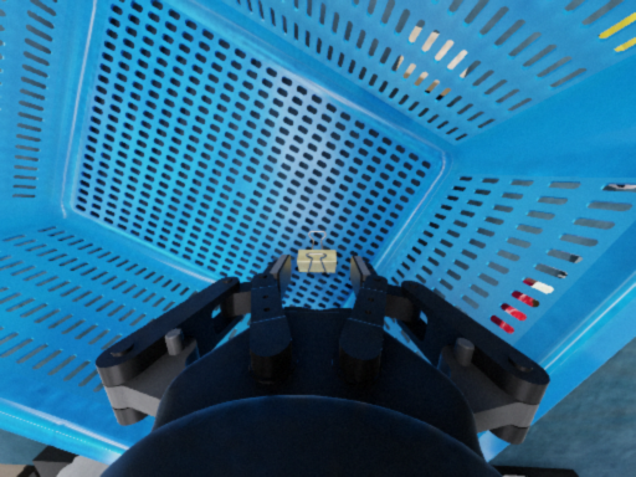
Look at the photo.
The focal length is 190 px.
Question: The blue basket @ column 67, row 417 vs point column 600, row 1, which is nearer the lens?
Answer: point column 600, row 1

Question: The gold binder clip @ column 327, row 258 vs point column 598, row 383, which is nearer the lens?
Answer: gold binder clip @ column 327, row 258

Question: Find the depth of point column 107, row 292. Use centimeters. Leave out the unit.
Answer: 13.2

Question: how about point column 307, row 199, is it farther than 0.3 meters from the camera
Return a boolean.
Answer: False

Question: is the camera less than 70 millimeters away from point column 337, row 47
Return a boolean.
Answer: False

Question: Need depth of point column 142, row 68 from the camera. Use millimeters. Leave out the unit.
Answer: 132

